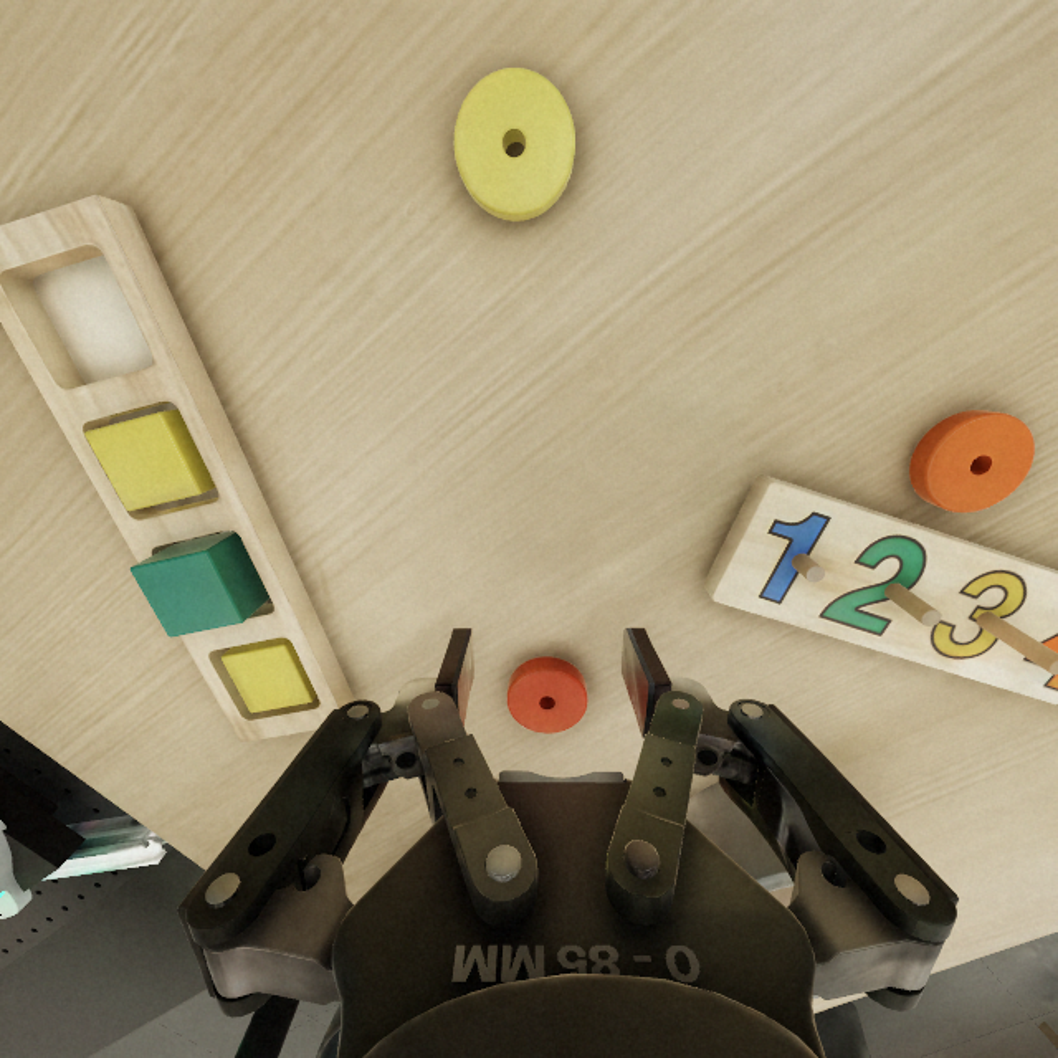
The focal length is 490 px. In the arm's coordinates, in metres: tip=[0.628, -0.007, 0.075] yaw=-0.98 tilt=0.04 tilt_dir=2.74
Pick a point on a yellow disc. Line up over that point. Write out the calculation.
Yellow disc: at (536, 181)
Spot straight below the gripper: (547, 605)
Gap right in the picture ≈ -0.006 m
Gap up in the picture ≈ 0.155 m
Picture right, in the arm's axes = (cos(yaw), sin(yaw)) = (cos(-0.98), sin(-0.98)) = (0.557, -0.830)
Picture up, in the arm's axes = (-sin(yaw), cos(yaw)) = (0.830, 0.557)
Move = gap right × picture right + gap up × picture up = -0.006 × (0.557, -0.830) + 0.155 × (0.830, 0.557) = (0.125, 0.091) m
Target = tip + move = (0.628, -0.007) + (0.125, 0.091) = (0.753, 0.084) m
Distance to move = √(0.125² + 0.091²) = 0.155 m
Lined up already (within 0.02 m)? 0.155 ≥ 0.02, so no
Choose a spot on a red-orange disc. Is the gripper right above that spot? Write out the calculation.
Red-orange disc: at (559, 703)
Spot straight below the gripper: (547, 605)
Gap right in the picture ≈ 0.006 m
Gap up in the picture ≈ -0.045 m
Picture right, in the arm's axes = (cos(yaw), sin(yaw)) = (cos(-0.98), sin(-0.98)) = (0.557, -0.830)
Picture up, in the arm's axes = (-sin(yaw), cos(yaw)) = (0.830, 0.557)
Move = gap right × picture right + gap up × picture up = 0.006 × (0.557, -0.830) + (-0.045) × (0.830, 0.557) = (-0.034, -0.030) m
Target = tip + move = (0.628, -0.007) + (-0.034, -0.030) = (0.594, -0.037) m
Distance to move = √((-0.034)² + (-0.030)²) = 0.045 m
Lined up (within 0.02 m)? 0.045 ≥ 0.02, so no
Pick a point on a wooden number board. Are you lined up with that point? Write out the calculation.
Wooden number board: at (880, 597)
Spot straight below the gripper: (547, 605)
Gap right in the picture ≈ 0.133 m
Gap up in the picture ≈ 0.013 m
Picture right, in the arm's axes = (cos(yaw), sin(yaw)) = (cos(-0.98), sin(-0.98)) = (0.557, -0.830)
Picture up, in the arm's axes = (-sin(yaw), cos(yaw)) = (0.830, 0.557)
Move = gap right × picture right + gap up × picture up = 0.133 × (0.557, -0.830) + 0.013 × (0.830, 0.557) = (0.085, -0.103) m
Target = tip + move = (0.628, -0.007) + (0.085, -0.103) = (0.713, -0.110) m
Distance to move = √(0.085² + (-0.103)²) = 0.134 m
Lined up (within 0.02 m)? 0.134 ≥ 0.02, so no
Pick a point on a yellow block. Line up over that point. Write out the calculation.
Yellow block: at (164, 458)
Spot straight below the gripper: (547, 605)
Gap right in the picture ≈ -0.140 m
Gap up in the picture ≈ 0.069 m
Picture right, in the arm's axes = (cos(yaw), sin(yaw)) = (cos(-0.98), sin(-0.98)) = (0.557, -0.830)
Picture up, in the arm's axes = (-sin(yaw), cos(yaw)) = (0.830, 0.557)
Move = gap right × picture right + gap up × picture up = -0.140 × (0.557, -0.830) + 0.069 × (0.830, 0.557) = (-0.021, 0.155) m
Target = tip + move = (0.628, -0.007) + (-0.021, 0.155) = (0.607, 0.148) m
Distance to move = √((-0.021)² + 0.155²) = 0.156 m
Lined up already (within 0.02 m)? 0.156 ≥ 0.02, so no
